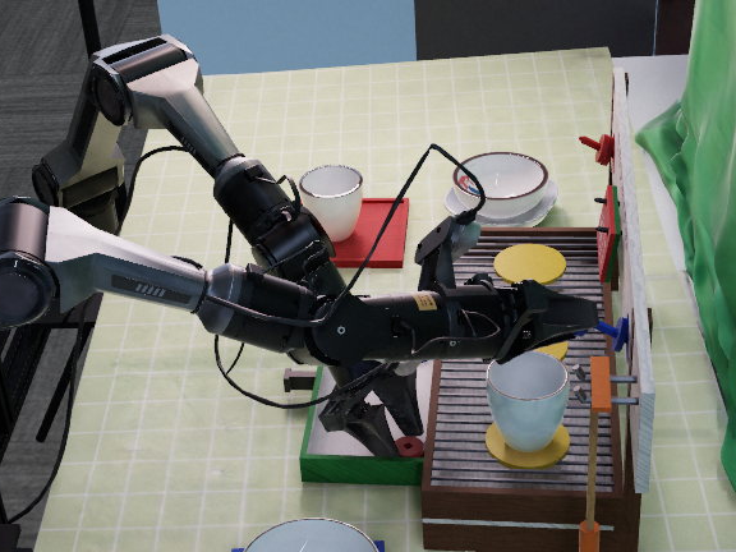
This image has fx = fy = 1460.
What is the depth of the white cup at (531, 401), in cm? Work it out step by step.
Real span ≈ 6.8 cm
Edge pixels: (488, 401), (567, 401)
Span in the image = 567 - 488 = 79 px
Depth = focal length × real span / span in the image = 1460 × 6.8 / 79 = 125.7 cm
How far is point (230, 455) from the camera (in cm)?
147.0
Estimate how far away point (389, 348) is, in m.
1.16
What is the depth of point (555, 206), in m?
1.79
